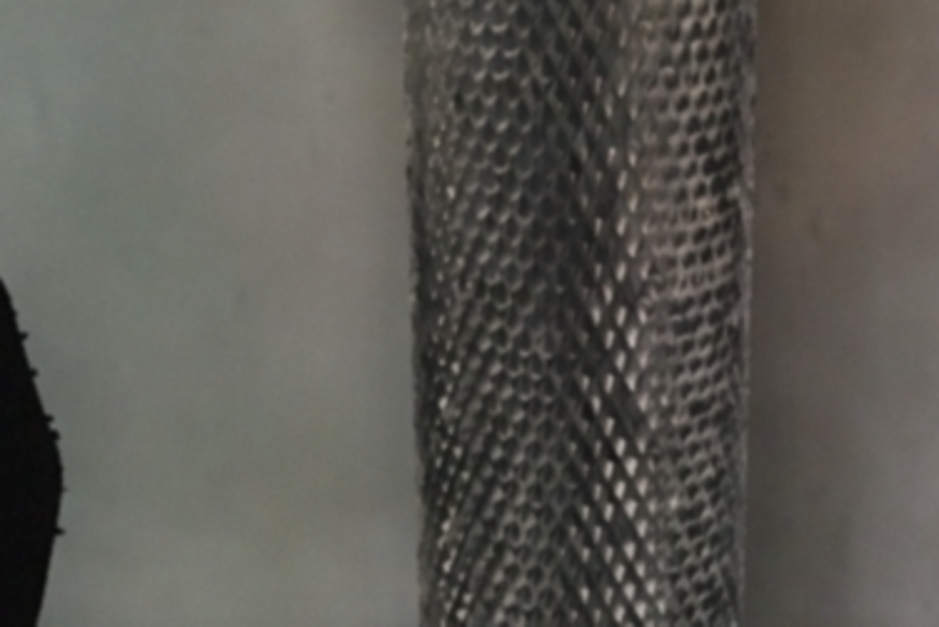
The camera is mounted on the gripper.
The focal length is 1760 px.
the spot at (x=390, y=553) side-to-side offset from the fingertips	left: 0.020 m
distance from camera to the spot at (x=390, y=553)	0.168 m
